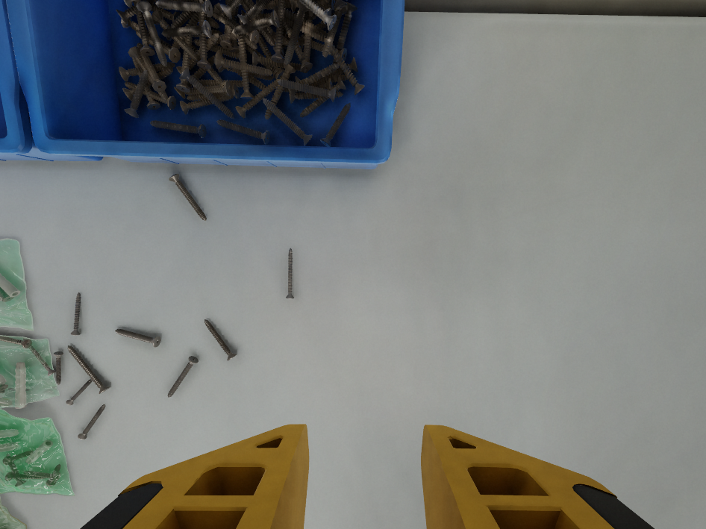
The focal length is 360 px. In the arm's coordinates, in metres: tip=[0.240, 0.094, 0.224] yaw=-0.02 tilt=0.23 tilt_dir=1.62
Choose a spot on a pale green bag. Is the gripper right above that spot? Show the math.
Pale green bag: pixel (20, 371)
Where the gripper would land: (367, 310)
Error right in the image ≈ -0.220 m
Error up in the image ≈ -0.041 m
Image right, in the arm's axes = (cos(yaw), sin(yaw)) = (cos(-0.02), sin(-0.02)) = (1.000, -0.020)
Image up, in the arm's axes = (-sin(yaw), cos(yaw)) = (0.020, 1.000)
Move = error right · image right + error up · image up = -0.220 · (1.000, -0.020) + (-0.041) · (0.020, 1.000) = (-0.221, -0.037) m
Target = tip + move = (0.240, 0.094) + (-0.221, -0.037) = (0.019, 0.057) m
Distance to move = √((-0.221)² + (-0.037)²) = 0.224 m
Lined up (within 0.02 m)? 0.224 ≥ 0.02, so no
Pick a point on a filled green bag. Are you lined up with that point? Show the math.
Filled green bag: pixel (19, 452)
Where the gripper would land: (367, 310)
Error right in the image ≈ -0.232 m
Error up in the image ≈ -0.099 m
Image right, in the arm's axes = (cos(yaw), sin(yaw)) = (cos(-0.02), sin(-0.02)) = (1.000, -0.020)
Image up, in the arm's axes = (-sin(yaw), cos(yaw)) = (0.020, 1.000)
Move = error right · image right + error up · image up = -0.232 · (1.000, -0.020) + (-0.099) · (0.020, 1.000) = (-0.234, -0.094) m
Target = tip + move = (0.240, 0.094) + (-0.234, -0.094) = (0.006, 0.000) m
Distance to move = √((-0.234)² + (-0.094)²) = 0.252 m
Lined up (within 0.02 m)? 0.252 ≥ 0.02, so no
